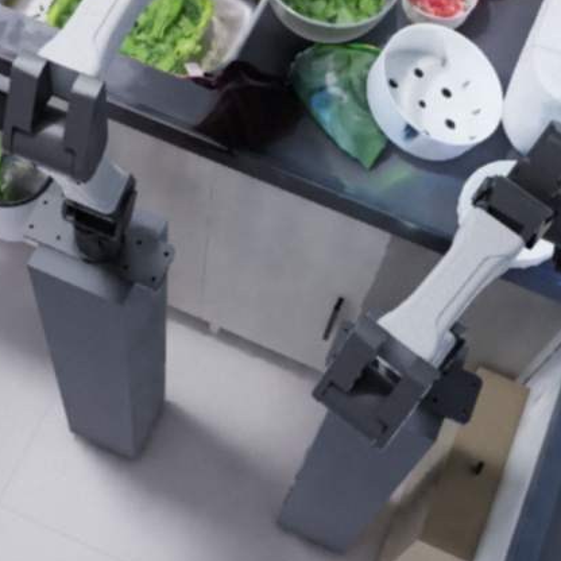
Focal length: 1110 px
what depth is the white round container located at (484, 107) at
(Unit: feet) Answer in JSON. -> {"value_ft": 5.3}
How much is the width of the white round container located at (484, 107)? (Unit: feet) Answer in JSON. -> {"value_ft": 0.6}
